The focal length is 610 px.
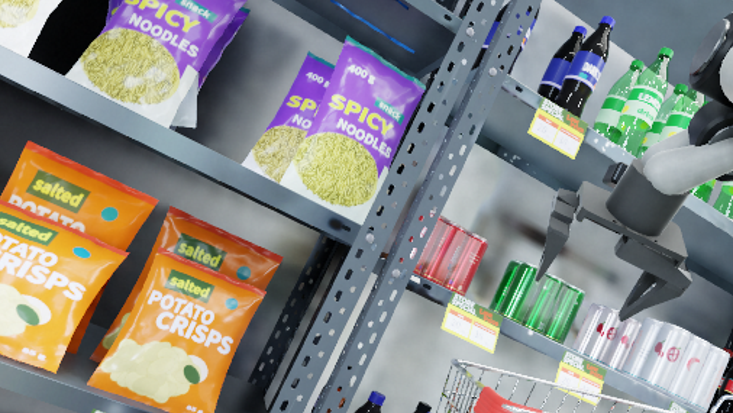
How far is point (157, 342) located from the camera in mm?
966

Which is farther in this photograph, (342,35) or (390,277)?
(342,35)

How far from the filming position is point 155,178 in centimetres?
129.9

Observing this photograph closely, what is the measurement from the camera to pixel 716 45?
17.16 inches

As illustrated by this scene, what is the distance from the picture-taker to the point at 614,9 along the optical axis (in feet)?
4.484

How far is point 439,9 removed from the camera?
3.341 ft

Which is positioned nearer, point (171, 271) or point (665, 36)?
point (171, 271)

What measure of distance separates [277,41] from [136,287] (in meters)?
0.589

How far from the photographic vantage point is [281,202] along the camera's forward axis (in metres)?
0.964

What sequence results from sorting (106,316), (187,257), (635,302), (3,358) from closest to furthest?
(635,302), (3,358), (187,257), (106,316)

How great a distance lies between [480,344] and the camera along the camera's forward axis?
0.995 metres

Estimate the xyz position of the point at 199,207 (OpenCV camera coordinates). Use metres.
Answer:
(-0.341, 0.005, 1.317)

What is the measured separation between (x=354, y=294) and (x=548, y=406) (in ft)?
2.625

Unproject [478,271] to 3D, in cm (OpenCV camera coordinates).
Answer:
(27.3, 15.8, 145.6)

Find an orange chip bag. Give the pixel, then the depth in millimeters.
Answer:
[174, 329], 979 millimeters

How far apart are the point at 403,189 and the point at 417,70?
456mm

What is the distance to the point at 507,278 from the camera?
1.360 m

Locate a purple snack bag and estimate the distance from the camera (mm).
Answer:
[142, 67], 1027 mm

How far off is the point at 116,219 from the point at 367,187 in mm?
419
